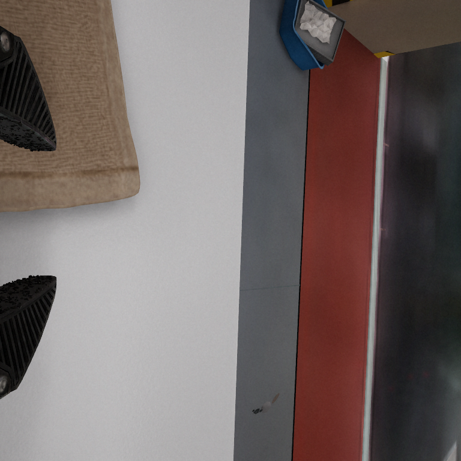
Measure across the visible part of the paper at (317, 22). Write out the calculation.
True size ≈ 10.2 cm
Opposite edges: (310, 34), (324, 13)
Apparent size = √((324 − 310)² + (34 − 13)²) = 25 px
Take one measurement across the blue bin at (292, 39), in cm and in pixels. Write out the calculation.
True size ≈ 27.3 cm
Opposite edges: (283, 4), (309, 68)
Apparent size = √((309 − 283)² + (68 − 4)²) = 69 px
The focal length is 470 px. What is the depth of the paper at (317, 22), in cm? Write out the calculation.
Distance = focal length × true size / apparent size = 470 × 10.2 / 25 = 191.8 cm
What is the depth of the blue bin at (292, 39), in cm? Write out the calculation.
Distance = focal length × true size / apparent size = 470 × 27.3 / 69 = 186.0 cm
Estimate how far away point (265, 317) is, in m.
1.85
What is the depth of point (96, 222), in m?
0.27
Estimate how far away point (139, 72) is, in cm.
29.4
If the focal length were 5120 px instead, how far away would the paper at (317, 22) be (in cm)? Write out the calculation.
Distance = focal length × true size / apparent size = 5120 × 10.2 / 25 = 2089.0 cm
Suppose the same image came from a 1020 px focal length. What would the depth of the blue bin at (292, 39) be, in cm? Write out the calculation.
Distance = focal length × true size / apparent size = 1020 × 27.3 / 69 = 403.6 cm
